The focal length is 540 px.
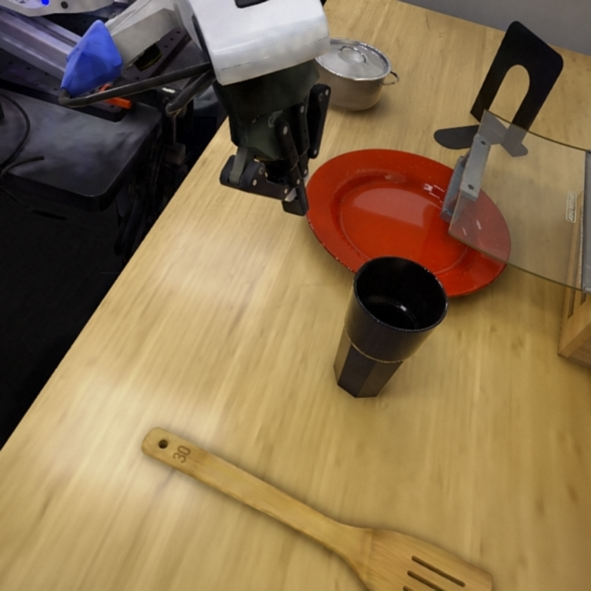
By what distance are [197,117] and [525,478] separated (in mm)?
1401

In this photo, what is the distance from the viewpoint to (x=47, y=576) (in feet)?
1.241

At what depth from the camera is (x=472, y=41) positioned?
3.436 feet

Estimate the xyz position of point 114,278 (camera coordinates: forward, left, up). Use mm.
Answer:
(1423, 482, 46)

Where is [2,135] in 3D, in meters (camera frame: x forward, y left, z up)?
(0.634, 0.347, 0.190)

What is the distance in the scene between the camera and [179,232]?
605 millimetres

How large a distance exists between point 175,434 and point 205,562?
4.14 inches

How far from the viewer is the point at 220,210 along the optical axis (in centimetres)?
63.8

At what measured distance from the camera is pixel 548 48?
2.345ft

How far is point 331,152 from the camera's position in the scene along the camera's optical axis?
74.6 centimetres

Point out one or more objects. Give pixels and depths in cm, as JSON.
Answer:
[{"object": "grey mini oven", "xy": [491, 191], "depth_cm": 63.5}, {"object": "steel pot lid", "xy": [346, 54], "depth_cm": 81.7}, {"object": "black cup", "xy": [405, 297], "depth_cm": 47.6}, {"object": "wooden spatula", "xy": [382, 557], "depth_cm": 41.4}, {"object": "black bookend", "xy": [520, 51], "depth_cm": 75.7}]

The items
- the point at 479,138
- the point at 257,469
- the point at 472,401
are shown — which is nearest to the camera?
the point at 257,469

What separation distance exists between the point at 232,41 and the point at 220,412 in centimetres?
31.3

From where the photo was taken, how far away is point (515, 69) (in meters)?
1.001

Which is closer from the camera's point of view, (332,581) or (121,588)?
(121,588)

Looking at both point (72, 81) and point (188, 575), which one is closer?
point (72, 81)

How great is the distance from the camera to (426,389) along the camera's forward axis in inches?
20.73

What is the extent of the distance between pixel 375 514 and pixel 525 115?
612 mm
